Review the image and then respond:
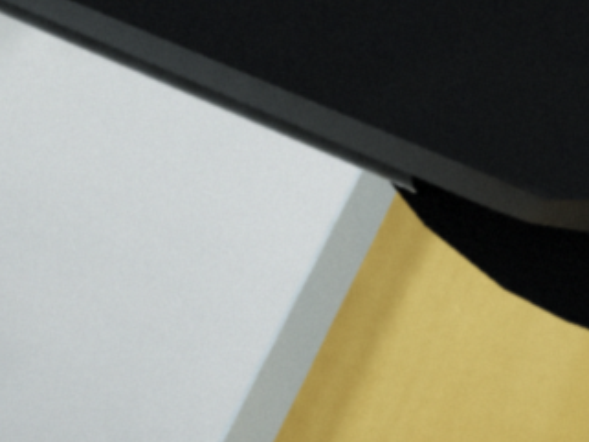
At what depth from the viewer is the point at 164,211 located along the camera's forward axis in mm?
720

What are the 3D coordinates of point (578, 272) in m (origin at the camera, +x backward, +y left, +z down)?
(-0.409, -0.027, 0.005)

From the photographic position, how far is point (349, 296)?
734 mm

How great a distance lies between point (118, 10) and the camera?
1.358ft

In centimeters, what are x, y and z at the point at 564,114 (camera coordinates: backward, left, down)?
(-38.6, -2.4, -0.9)

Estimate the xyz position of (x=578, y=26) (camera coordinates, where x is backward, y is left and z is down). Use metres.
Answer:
(-0.385, -0.025, -0.017)

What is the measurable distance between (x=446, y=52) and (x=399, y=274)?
34.8cm

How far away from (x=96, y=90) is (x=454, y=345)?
83 millimetres

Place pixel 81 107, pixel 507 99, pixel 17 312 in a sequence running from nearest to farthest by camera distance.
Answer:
pixel 507 99, pixel 17 312, pixel 81 107

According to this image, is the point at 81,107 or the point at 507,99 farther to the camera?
the point at 81,107

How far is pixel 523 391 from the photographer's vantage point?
2.320 ft

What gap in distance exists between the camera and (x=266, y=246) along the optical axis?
0.710 m

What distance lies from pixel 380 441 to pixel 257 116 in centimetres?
28.3

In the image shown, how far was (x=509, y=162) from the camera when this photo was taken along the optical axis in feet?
1.277

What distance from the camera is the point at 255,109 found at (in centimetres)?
41.4

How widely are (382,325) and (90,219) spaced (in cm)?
5.2

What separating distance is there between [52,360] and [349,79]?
28.5 cm

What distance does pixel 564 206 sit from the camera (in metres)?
0.387

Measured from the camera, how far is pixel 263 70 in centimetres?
40.4

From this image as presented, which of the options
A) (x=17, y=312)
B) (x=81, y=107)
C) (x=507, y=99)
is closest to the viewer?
(x=507, y=99)

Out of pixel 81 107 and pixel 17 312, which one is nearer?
pixel 17 312
